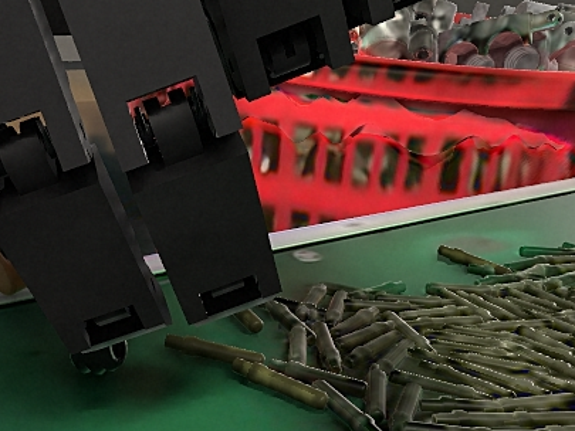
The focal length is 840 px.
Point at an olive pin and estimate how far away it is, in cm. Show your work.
Position in the image: (304, 396)
Opposite edges: (232, 363), (327, 402)
Size in pixels = √((327 - 232)² + (402 - 363)²) = 103 px
Real size ≈ 3.2 cm
Depth = focal length × real size / size in pixels = 840 × 3.2 / 103 = 26.1 cm
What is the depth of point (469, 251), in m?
0.40
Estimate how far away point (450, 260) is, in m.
0.38
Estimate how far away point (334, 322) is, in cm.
30.1
